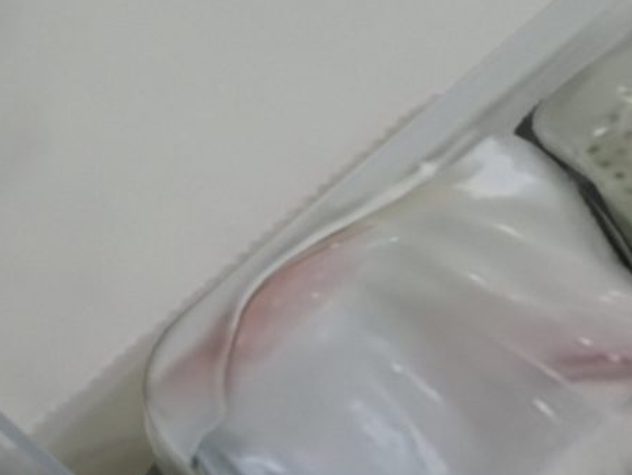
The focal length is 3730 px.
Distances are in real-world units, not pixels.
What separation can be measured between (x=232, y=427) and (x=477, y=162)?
0.107 metres

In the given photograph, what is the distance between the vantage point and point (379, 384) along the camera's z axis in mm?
953

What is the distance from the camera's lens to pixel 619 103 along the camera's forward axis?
1.012m

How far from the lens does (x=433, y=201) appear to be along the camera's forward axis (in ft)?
3.287

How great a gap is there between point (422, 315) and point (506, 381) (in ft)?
0.106

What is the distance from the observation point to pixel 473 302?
965mm

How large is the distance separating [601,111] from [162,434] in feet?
0.496

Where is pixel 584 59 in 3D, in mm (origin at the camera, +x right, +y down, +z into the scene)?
(75, -50, 1039)

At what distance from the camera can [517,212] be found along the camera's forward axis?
0.997m

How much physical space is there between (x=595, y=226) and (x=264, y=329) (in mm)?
94

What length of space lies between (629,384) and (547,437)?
2.6cm

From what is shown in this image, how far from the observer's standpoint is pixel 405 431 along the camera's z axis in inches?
37.21

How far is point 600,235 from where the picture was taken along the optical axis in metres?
0.994

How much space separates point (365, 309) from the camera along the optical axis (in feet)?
3.182

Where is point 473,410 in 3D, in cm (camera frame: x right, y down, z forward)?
(4.0, 4.4, 94.1)

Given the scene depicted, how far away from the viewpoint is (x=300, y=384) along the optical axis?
0.964 meters

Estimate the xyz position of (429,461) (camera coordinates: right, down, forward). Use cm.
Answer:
(2.9, 5.6, 94.0)

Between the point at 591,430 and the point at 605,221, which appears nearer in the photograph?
the point at 591,430

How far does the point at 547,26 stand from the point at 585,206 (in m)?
0.065
